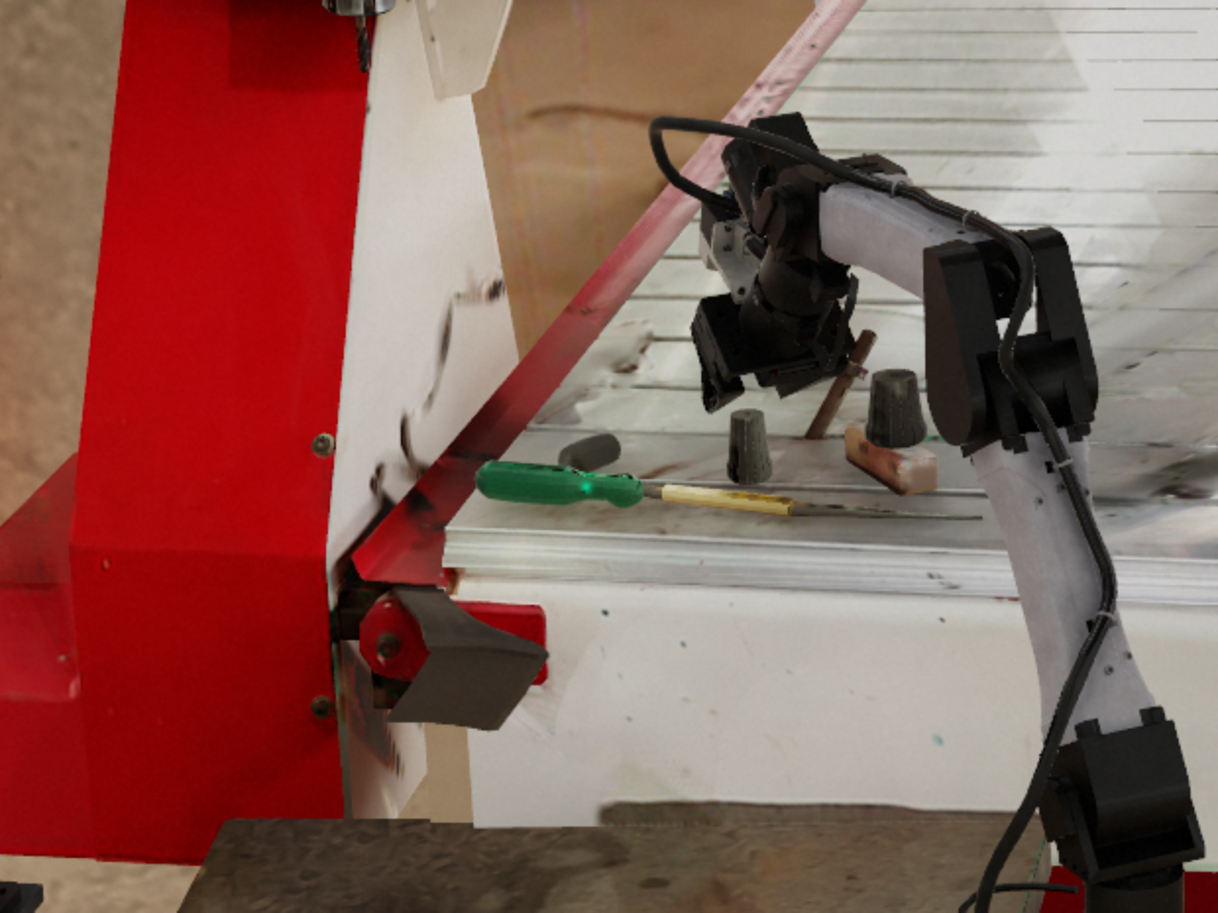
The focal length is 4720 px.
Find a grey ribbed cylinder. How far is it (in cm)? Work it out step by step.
Position in the image: (747, 468)
Endpoints: (749, 408), (749, 484)
Size in the image = 484 − 408 = 76 px
True size ≈ 5.5 cm
Distance = focal length × true size / size in the image = 4720 × 5.5 / 76 = 341.6 cm
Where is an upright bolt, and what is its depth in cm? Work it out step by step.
Position in the image: (824, 421)
Endpoints: (815, 439), (875, 333)
Size in the image = √((875 − 815)² + (439 − 333)²) = 122 px
True size ≈ 9.1 cm
Distance = focal length × true size / size in the image = 4720 × 9.1 / 122 = 352.1 cm
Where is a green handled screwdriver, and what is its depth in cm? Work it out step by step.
Position in the image: (494, 485)
Endpoints: (475, 479), (982, 519)
Size in the image = √((982 − 475)² + (519 − 479)²) = 509 px
True size ≈ 36.6 cm
Distance = focal length × true size / size in the image = 4720 × 36.6 / 509 = 339.4 cm
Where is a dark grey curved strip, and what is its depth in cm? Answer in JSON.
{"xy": [468, 688], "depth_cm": 326.9}
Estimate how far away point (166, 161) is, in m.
3.54
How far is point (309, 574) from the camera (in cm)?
343.8
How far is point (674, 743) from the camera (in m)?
3.39
